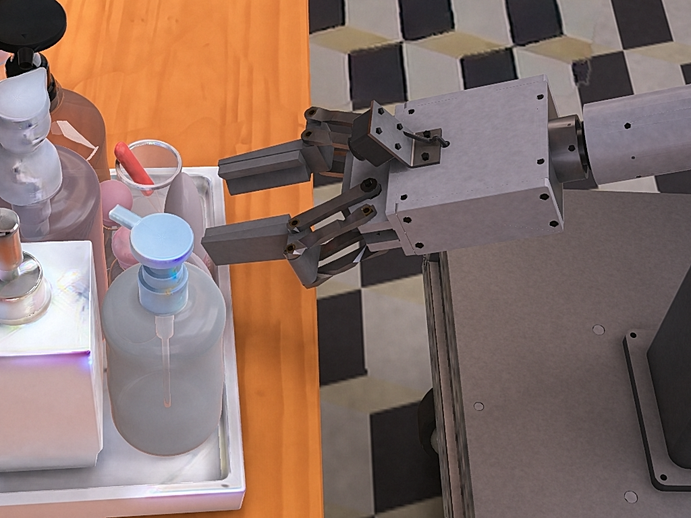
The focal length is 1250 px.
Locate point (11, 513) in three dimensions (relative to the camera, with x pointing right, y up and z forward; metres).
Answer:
(-0.191, -0.146, 0.715)

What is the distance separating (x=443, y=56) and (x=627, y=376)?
100.7cm

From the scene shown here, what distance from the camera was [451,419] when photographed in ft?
4.251

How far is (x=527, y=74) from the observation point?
6.928ft

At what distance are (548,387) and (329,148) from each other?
19.92 inches

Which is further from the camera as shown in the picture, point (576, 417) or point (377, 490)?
point (377, 490)

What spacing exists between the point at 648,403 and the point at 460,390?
180mm

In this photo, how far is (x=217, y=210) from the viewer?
85.3cm

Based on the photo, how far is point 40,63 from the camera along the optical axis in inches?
28.39

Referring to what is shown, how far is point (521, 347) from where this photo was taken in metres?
1.238

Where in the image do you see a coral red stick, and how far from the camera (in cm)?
[120, 153], 81.1 cm

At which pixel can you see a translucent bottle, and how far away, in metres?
(154, 361), 0.663 metres

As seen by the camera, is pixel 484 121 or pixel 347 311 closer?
pixel 484 121

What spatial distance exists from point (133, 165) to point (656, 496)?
0.605 m

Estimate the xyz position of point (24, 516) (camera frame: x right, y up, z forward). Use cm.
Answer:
(-18.5, -14.9, 72.1)

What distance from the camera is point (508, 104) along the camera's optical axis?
0.724m

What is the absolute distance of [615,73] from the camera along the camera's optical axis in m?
2.133

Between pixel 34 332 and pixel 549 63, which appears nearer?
pixel 34 332

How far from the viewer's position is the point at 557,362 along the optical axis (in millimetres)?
1231
